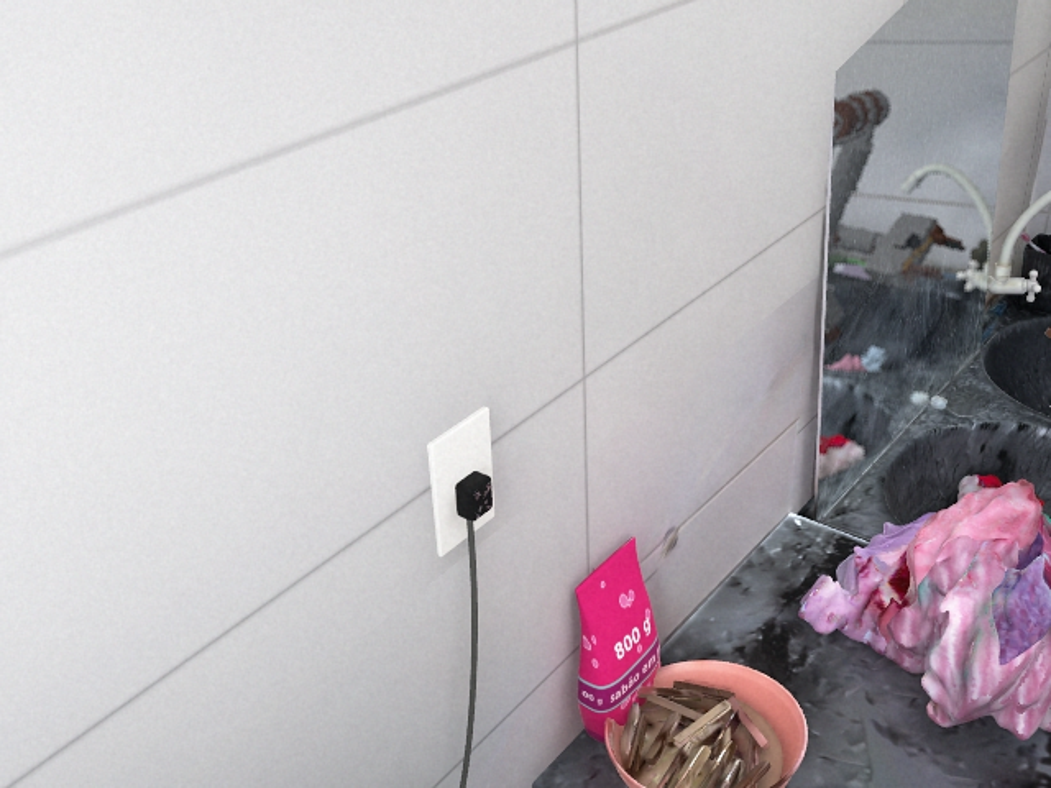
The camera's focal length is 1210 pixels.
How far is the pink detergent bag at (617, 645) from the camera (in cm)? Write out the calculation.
Physical size ≈ 19.3 cm
Opposite edges: (616, 550), (619, 725)
Apparent size = √((619 − 616)² + (725 − 550)²) = 175 px
Depth = focal length × physical size ÷ apparent size = 1210 × 19.3 ÷ 175 = 133.4 cm
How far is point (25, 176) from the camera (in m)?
0.64
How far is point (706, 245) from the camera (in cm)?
129.8
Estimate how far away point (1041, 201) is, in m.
2.08
